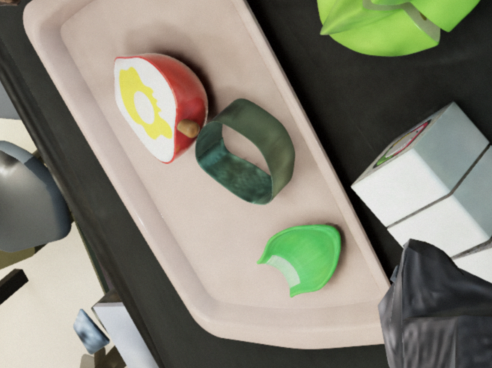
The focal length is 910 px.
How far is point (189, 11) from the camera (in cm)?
41.3
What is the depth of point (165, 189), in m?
0.499
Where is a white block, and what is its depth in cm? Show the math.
Pixel: (427, 147)
Opposite edges: (371, 210), (472, 122)
Size in the image = sqrt((472 - 371)^2 + (210 - 122)^2) = 134 px
Actual size ≈ 5.1 cm
Distance from the camera = focal length * actual size / size in the image = 910 * 5.1 / 134 = 34.6 cm
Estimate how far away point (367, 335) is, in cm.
44.1
